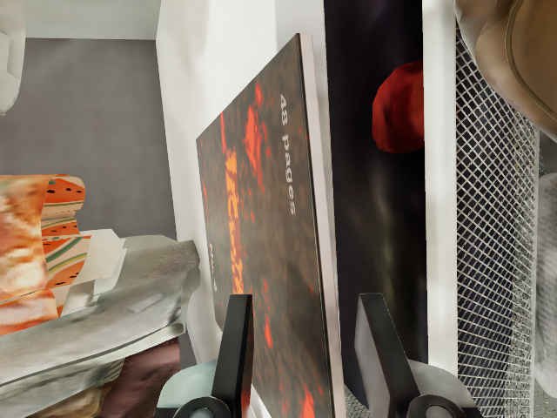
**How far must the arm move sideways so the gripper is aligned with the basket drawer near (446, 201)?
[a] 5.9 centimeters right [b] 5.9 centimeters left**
[a] 5.9 centimeters right

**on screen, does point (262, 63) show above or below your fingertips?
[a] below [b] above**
[b] above

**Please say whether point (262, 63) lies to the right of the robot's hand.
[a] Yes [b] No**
[b] No

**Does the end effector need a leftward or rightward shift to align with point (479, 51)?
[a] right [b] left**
[a] right

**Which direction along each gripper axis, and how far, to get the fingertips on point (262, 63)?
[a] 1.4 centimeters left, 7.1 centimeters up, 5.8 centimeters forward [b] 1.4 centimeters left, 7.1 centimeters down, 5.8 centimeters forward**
[a] 1.4 centimeters left, 7.1 centimeters up, 5.8 centimeters forward

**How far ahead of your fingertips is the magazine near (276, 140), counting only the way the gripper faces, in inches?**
1.0 inches.

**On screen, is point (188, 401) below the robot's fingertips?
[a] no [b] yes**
[b] yes

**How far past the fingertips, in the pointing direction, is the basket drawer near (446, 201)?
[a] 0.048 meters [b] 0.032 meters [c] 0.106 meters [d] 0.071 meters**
[a] 0.048 meters

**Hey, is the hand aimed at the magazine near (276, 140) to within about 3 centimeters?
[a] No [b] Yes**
[a] No

